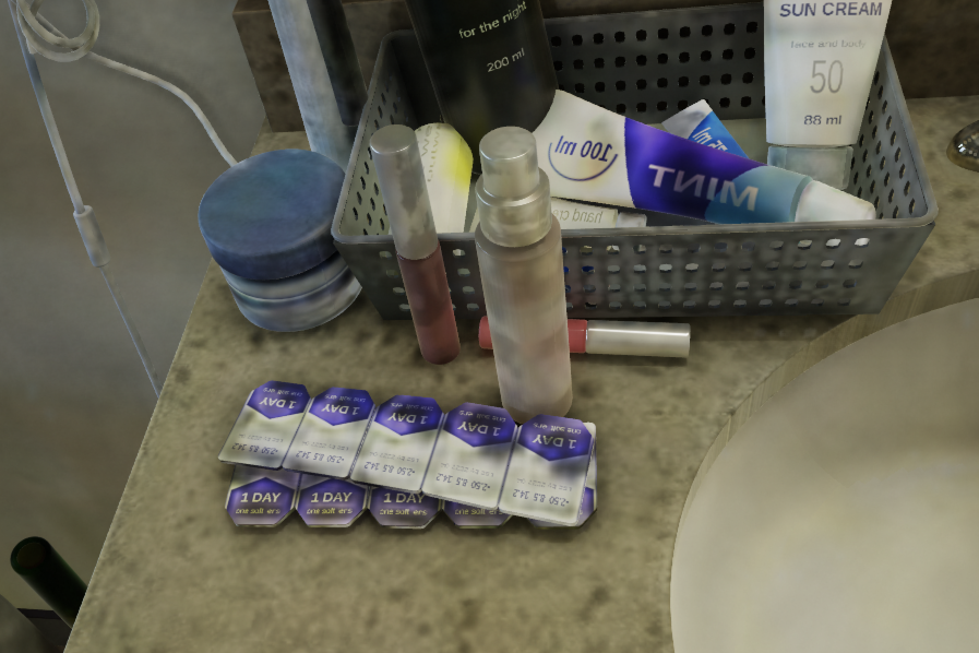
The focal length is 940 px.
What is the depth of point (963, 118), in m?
0.45
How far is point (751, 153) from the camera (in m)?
0.45
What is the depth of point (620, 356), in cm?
39.3
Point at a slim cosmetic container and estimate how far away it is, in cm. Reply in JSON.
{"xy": [440, 320], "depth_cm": 38.4}
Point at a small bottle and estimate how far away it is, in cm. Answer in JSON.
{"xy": [512, 316], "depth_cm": 32.6}
